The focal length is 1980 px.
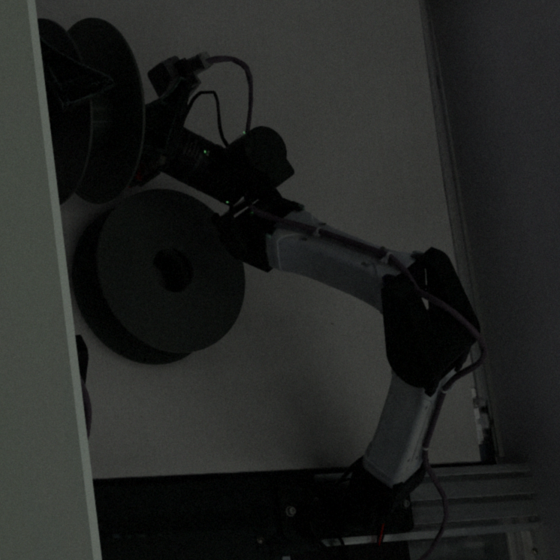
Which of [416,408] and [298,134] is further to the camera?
[298,134]

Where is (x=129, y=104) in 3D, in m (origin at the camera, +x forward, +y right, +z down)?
(2.068, -0.158, -0.184)

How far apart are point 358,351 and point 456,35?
522 millimetres

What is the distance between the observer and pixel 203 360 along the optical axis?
2.412 metres

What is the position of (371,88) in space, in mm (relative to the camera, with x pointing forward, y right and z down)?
(2668, 123, -258)

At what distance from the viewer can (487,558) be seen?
8.640ft

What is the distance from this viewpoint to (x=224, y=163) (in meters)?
2.226

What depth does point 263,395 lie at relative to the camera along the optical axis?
2.447 m

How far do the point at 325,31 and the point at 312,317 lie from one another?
1.330 feet

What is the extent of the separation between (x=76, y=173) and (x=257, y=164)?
24.0 centimetres

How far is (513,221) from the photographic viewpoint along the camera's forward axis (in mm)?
2685

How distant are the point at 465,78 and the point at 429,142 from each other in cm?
13.1

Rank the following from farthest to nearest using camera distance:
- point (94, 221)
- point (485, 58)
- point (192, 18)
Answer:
1. point (485, 58)
2. point (192, 18)
3. point (94, 221)

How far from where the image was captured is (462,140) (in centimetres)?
277.6

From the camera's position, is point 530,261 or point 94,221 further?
point 530,261

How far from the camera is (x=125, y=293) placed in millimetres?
2297

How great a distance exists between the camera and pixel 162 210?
2.354m
